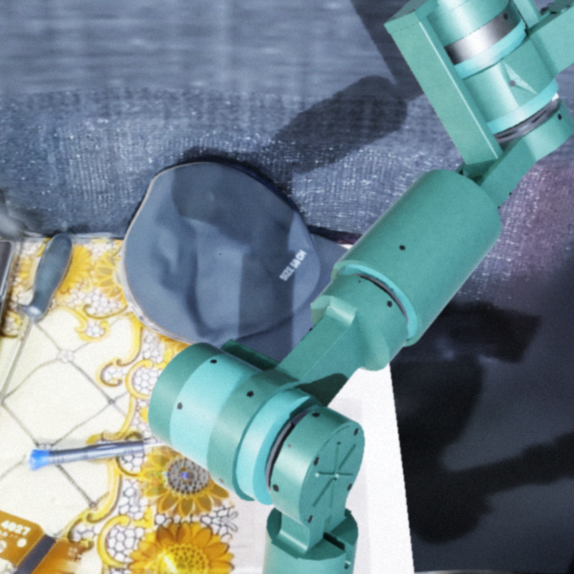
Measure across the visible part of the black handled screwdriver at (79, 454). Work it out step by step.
Actual span ~ 9.6 cm
Edge pixels: (26, 459), (144, 448)
Apparent span = sqrt((144 - 26)**2 + (459 - 448)**2) = 119 px
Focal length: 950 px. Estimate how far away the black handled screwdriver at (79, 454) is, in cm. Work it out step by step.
Depth = focal length * actual span / apparent span = 950 * 9.6 / 119 = 76.6 cm
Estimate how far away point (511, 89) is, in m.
0.572
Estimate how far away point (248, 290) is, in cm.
90.4
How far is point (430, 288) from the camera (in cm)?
50.0
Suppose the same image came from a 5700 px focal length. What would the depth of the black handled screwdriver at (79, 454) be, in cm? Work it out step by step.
Depth = focal length * actual span / apparent span = 5700 * 9.6 / 119 = 459.8 cm
